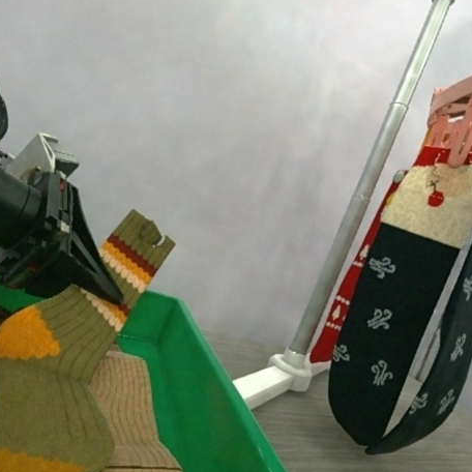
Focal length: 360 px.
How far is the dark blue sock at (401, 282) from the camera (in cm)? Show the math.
True size: about 27.3 cm
Edges: (340, 426), (451, 167)
Size in pixels = sqrt((451 - 340)^2 + (426 - 167)^2) = 282 px
Distance = focal length * true size / size in pixels = 360 * 27.3 / 282 = 34.9 cm
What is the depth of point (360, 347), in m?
0.366
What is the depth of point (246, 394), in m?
0.361
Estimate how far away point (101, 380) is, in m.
0.306
